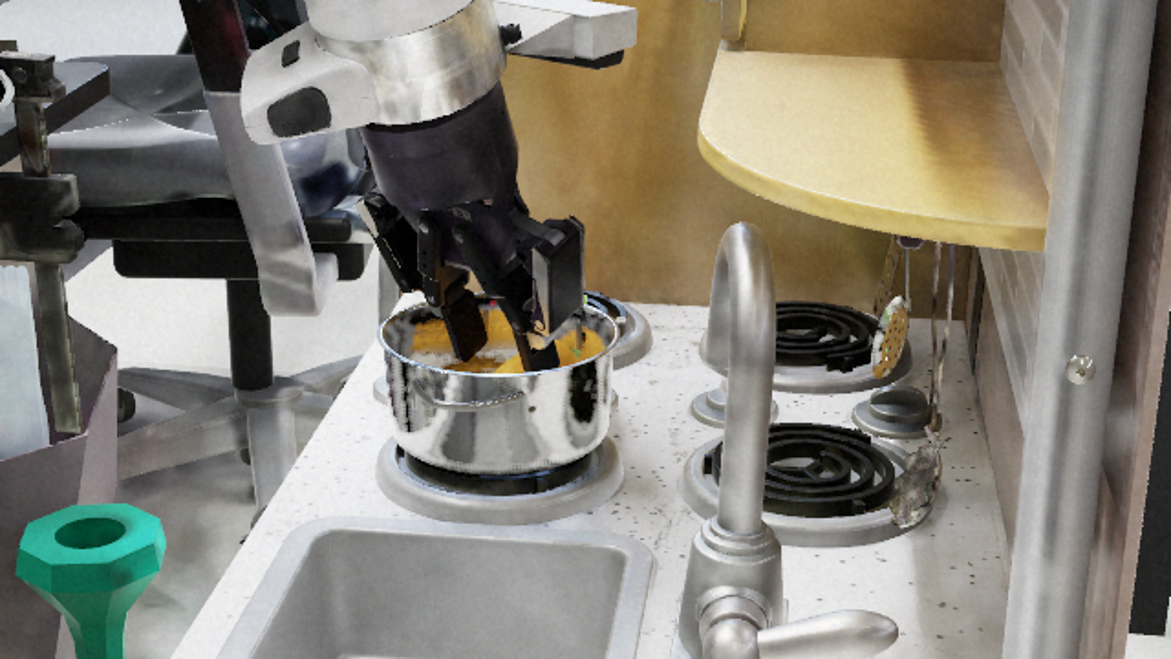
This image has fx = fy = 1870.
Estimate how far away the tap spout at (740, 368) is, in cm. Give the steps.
Real span ≈ 13.1 cm
Edges: (740, 223), (740, 532)
Span in pixels = 532 − 223 = 309 px
Distance = focal length × real span ÷ span in pixels = 1870 × 13.1 ÷ 309 = 79.3 cm
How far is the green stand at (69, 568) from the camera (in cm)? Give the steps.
Real span ≈ 11.5 cm
Edges: (18, 548), (138, 595)
Span in pixels = √((138 − 18)² + (595 − 548)²) = 129 px
Distance = focal length × real span ÷ span in pixels = 1870 × 11.5 ÷ 129 = 166.7 cm
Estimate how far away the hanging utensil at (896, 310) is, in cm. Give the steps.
Real span ≈ 6.7 cm
Edges: (880, 378), (909, 262)
Span in pixels = √((909 − 880)² + (378 − 262)²) = 120 px
Distance = focal length × real span ÷ span in pixels = 1870 × 6.7 ÷ 120 = 104.4 cm
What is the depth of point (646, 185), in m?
1.249
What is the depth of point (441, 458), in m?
0.967
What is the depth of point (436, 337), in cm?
105.0
